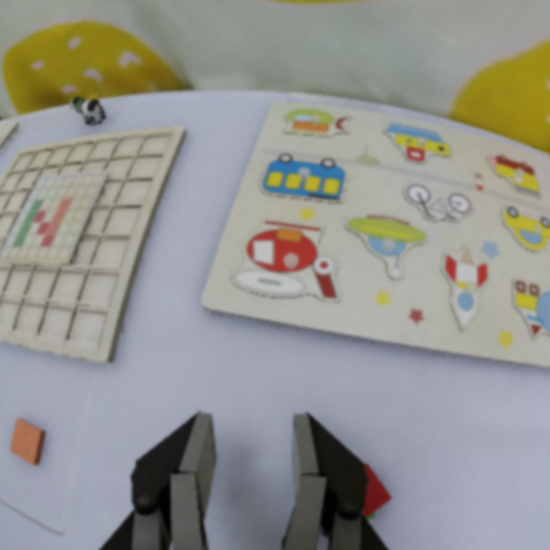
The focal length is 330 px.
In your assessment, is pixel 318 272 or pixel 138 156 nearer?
pixel 318 272

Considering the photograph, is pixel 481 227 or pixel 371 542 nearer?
pixel 371 542

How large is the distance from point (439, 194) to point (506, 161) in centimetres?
10.7

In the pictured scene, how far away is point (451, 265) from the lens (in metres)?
0.207

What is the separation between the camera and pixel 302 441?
11.2 centimetres

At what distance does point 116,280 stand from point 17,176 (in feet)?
0.713

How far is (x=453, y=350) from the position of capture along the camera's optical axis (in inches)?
7.14

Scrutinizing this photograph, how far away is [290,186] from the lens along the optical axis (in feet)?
0.788

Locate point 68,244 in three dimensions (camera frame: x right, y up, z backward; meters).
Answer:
(-0.159, 0.026, -0.224)

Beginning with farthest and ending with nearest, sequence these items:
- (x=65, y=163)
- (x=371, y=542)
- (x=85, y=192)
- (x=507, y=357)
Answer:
(x=65, y=163) > (x=85, y=192) > (x=507, y=357) > (x=371, y=542)

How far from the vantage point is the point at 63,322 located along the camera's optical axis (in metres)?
0.200

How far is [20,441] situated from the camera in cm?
15.9

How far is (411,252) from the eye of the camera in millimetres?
213

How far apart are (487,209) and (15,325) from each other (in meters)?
0.382

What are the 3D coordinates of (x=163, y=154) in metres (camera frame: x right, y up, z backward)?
(-0.095, 0.104, -0.264)

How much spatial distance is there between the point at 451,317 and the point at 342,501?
148 mm

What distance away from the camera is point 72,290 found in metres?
0.211
